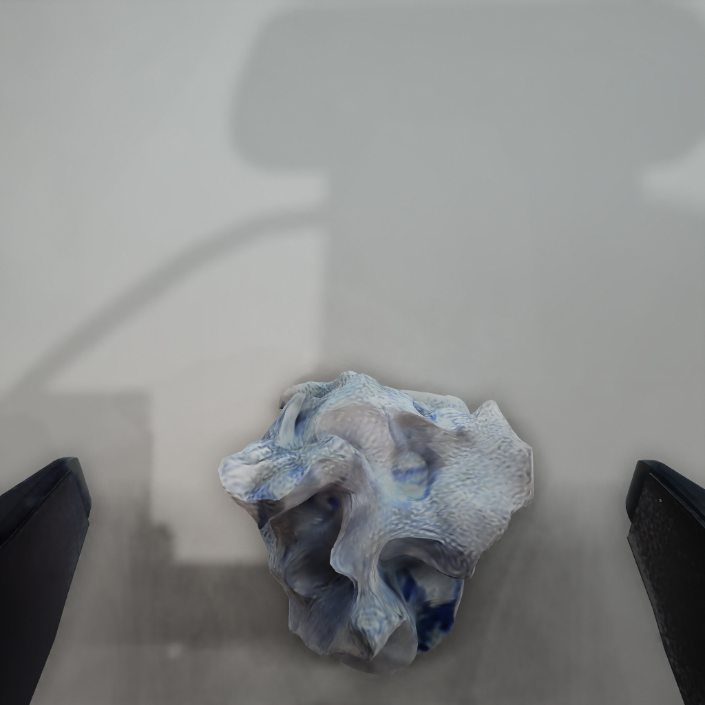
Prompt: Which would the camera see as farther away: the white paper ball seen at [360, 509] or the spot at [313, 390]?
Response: The spot at [313, 390]

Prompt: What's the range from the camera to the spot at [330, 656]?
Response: Roughly 99 mm

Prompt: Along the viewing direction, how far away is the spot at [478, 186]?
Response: Roughly 98 mm

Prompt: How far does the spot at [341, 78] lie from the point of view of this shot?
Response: Roughly 98 mm

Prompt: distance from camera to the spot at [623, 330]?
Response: Roughly 98 mm

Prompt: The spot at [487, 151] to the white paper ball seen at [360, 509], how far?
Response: Roughly 65 mm

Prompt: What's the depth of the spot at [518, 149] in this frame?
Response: Roughly 98 mm

